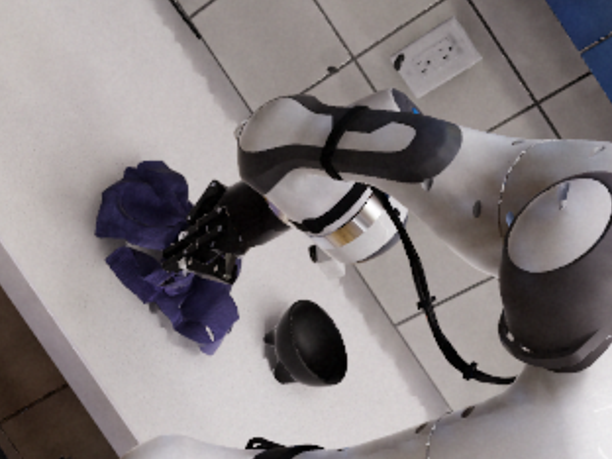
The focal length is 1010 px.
Prompt: How far does the black bowl near (312,344) sit from the spot at (554,6)? Roughly is fine.
Response: 24 inches

Prompt: How far does the purple cloth near (138,214) sit from the spot at (155,330)? Roughly is fine.
Response: 6 inches

Prompt: How far does the spot at (581,195) sit from the spot at (458,140)? Roughly is fine.
Response: 8 inches

Prompt: How far does the spot at (575,146) sit from the spot at (575,299)? Roughly is fine.
Response: 7 inches

